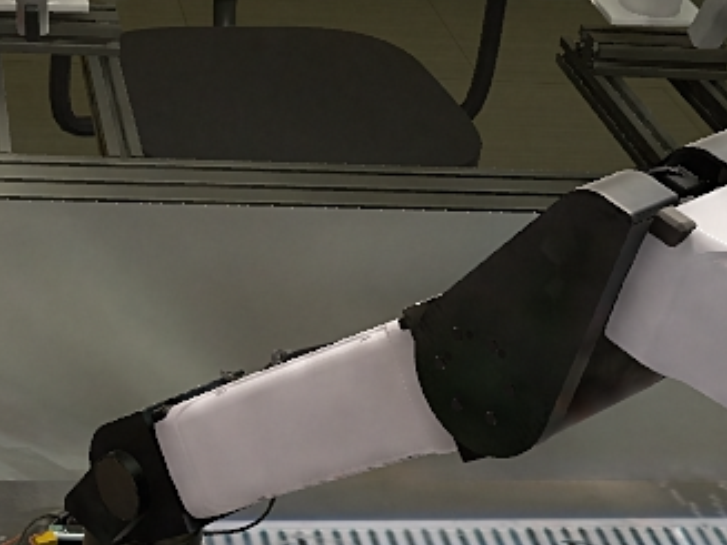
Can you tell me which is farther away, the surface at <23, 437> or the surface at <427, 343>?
surface at <23, 437>

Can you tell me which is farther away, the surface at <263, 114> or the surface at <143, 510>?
surface at <263, 114>

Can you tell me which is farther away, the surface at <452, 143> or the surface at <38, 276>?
surface at <452, 143>

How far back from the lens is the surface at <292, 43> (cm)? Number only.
238

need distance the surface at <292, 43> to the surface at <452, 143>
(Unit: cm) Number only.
34

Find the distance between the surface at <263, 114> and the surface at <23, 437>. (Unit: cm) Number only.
117

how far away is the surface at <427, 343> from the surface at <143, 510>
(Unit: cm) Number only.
24

